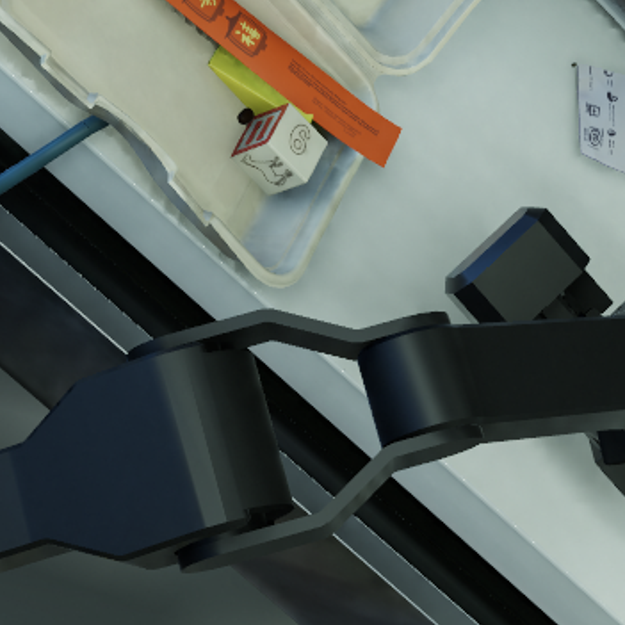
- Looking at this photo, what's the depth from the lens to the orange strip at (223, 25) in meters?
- 1.27 m
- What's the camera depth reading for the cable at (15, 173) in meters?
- 1.23 m
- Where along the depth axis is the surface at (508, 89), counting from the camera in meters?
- 1.41 m
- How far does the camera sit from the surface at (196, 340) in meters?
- 0.93 m
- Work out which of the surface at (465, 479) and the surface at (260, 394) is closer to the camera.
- The surface at (260, 394)
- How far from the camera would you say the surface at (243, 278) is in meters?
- 1.27 m
